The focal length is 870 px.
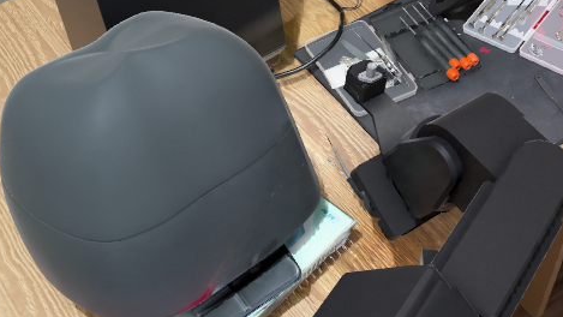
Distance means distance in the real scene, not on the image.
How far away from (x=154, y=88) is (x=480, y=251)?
259 mm

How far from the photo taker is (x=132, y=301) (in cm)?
67.4

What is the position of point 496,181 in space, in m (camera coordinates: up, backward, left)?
(-0.015, -0.569, -0.140)

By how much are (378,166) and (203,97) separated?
0.515 ft

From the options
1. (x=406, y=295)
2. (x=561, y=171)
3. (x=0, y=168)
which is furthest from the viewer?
(x=0, y=168)

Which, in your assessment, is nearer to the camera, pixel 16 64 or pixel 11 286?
pixel 11 286

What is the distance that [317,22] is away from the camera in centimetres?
100.8

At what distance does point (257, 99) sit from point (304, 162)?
3.12 inches

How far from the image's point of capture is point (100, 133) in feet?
2.009

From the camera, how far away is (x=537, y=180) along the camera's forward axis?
57.1 cm

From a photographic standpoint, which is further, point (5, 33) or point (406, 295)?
point (5, 33)

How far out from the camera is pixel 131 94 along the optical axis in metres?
0.621

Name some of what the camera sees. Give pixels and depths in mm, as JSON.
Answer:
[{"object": "large dark-grey rounded form", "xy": [201, 155], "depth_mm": 649}, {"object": "black power cable", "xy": [300, 67], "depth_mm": 935}, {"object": "black screwdriver case", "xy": [409, 58], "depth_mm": 955}]

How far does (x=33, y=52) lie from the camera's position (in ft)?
3.298

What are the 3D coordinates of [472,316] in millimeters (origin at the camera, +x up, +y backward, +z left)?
(-90, -496, -109)

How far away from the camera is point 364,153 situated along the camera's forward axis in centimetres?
88.3

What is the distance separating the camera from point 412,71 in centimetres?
94.3

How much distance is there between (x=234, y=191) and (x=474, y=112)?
19.0cm
